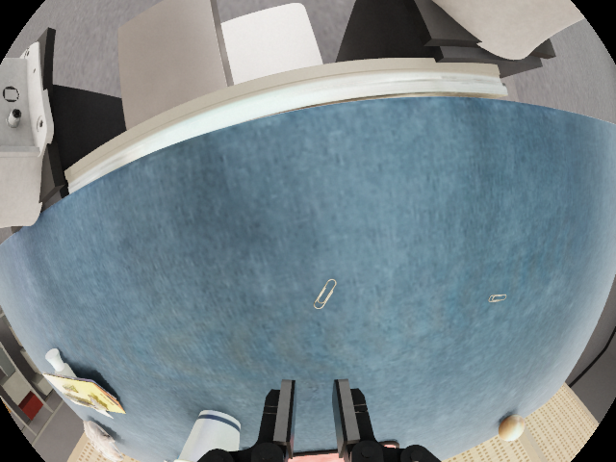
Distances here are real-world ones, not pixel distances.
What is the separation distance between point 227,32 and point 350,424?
0.897 m

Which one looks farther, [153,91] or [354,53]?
[354,53]

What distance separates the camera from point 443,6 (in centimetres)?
9.7

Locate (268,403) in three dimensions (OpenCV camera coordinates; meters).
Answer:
(-0.018, 0.080, 0.090)

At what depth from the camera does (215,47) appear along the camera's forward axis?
138 mm

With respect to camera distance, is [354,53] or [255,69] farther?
[255,69]

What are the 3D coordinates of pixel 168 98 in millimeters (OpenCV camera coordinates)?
(-110, -105, 149)

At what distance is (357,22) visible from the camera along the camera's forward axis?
232mm

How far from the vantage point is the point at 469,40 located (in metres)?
0.107

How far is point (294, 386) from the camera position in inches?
3.84

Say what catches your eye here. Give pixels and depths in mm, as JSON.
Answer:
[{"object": "peach ball", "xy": [505, 419], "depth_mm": 278}]

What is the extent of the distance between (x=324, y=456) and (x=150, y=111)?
1.623 ft

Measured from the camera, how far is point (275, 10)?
20.95 inches

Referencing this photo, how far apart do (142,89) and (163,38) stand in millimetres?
50

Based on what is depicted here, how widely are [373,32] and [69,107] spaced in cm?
36.8

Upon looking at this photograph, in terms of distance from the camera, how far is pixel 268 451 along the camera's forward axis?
0.061m

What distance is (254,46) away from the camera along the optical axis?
573mm
